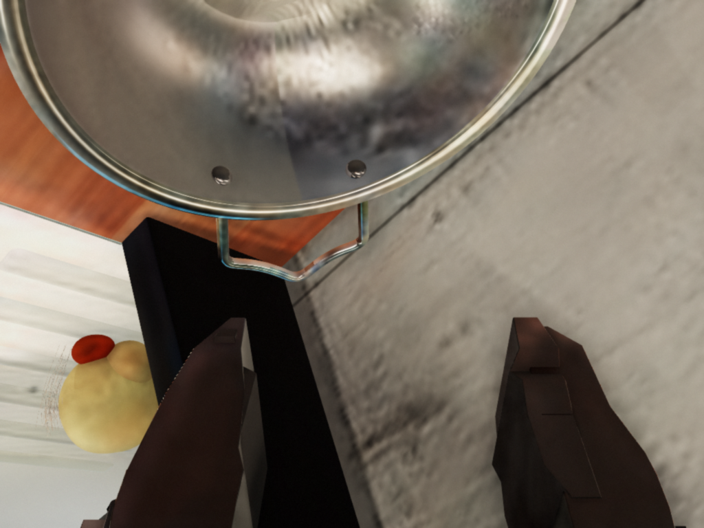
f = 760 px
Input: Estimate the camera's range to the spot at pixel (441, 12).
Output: I'd say 0.155 m.
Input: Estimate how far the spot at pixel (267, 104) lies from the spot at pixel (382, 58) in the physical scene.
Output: Roughly 0.026 m.
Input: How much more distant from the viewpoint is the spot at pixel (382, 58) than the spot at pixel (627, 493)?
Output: Depth difference is 0.059 m.
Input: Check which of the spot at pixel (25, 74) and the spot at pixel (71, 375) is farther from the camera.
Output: That would be the spot at pixel (71, 375).
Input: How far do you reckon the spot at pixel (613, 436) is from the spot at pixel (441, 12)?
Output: approx 0.090 m
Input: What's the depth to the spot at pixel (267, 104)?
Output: Roughly 0.162 m.
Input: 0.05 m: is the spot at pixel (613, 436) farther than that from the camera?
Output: Yes.
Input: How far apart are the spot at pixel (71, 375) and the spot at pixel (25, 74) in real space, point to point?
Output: Looks like 0.121 m.
